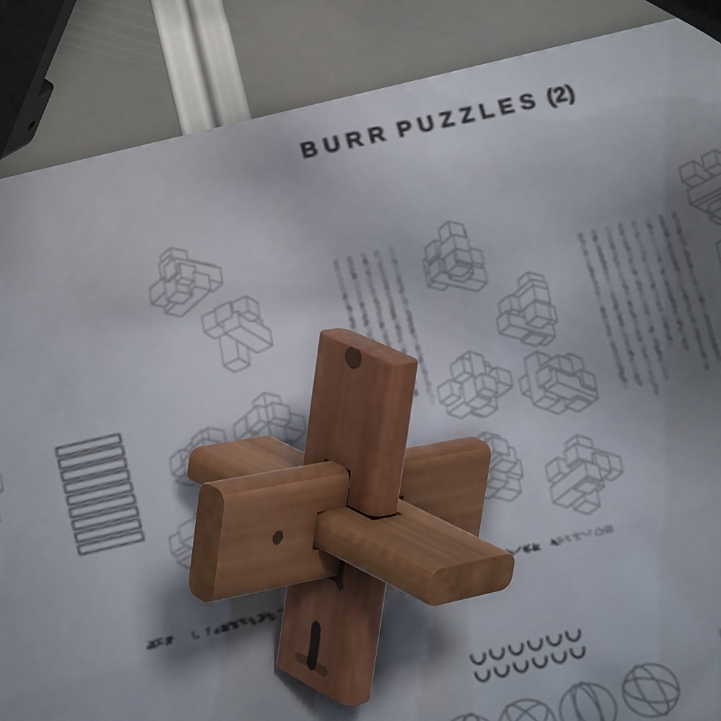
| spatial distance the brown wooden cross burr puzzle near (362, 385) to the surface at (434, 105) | 12cm. |
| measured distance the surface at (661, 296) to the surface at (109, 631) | 17cm. |
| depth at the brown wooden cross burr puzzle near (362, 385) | 60cm. |
